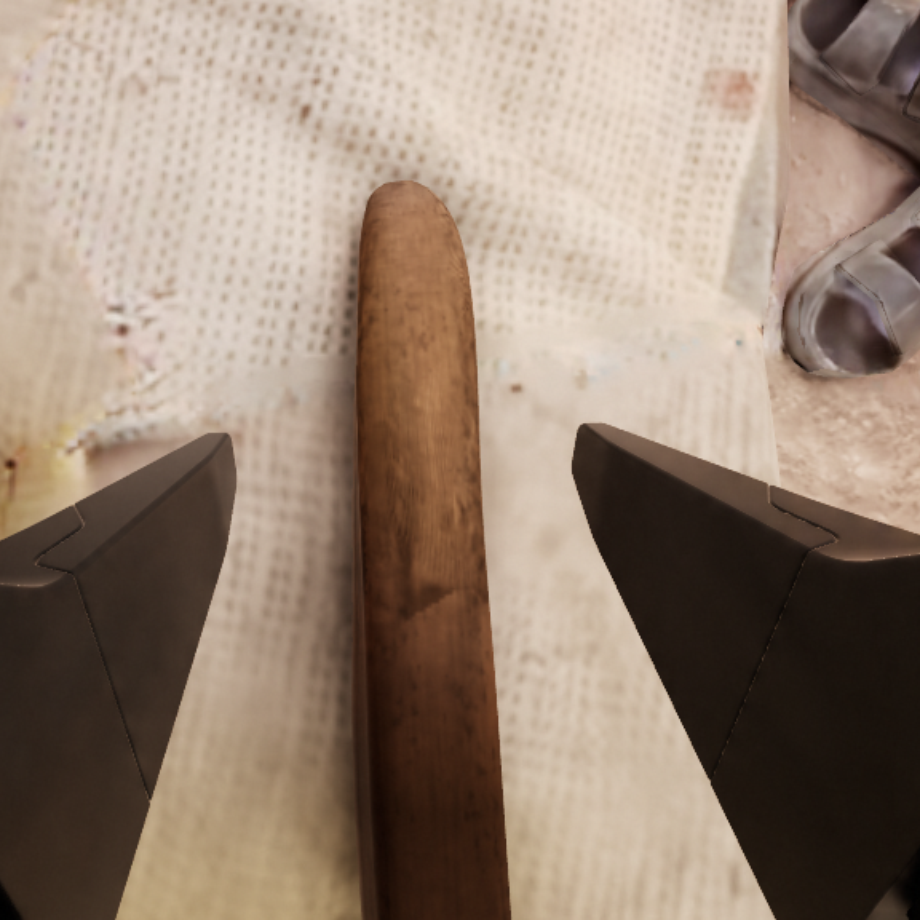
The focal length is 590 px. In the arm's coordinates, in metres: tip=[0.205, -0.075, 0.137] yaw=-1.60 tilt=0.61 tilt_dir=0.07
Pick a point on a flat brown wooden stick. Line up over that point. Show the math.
Flat brown wooden stick: pixel (416, 543)
Going straight down, the gripper lands at: (404, 472)
Gap right in the picture ≈ 0.002 m
Gap up in the picture ≈ -0.019 m
Picture right, in the arm's axes = (cos(yaw), sin(yaw)) = (cos(-1.60), sin(-1.60)) = (-0.029, -1.000)
Picture up, in the arm's axes = (-sin(yaw), cos(yaw)) = (1.000, -0.029)
Move = gap right * picture right + gap up * picture up = 0.002 * (-0.029, -1.000) + (-0.019) * (1.000, -0.029) = (-0.019, -0.001) m
Goal = tip + move = (0.205, -0.075) + (-0.019, -0.001) = (0.186, -0.076) m
Distance to move = sqrt((-0.019)^2 + (-0.001)^2) = 0.019 m
Already lined up (within 0.02 m)? 0.019 < 0.02, so yes
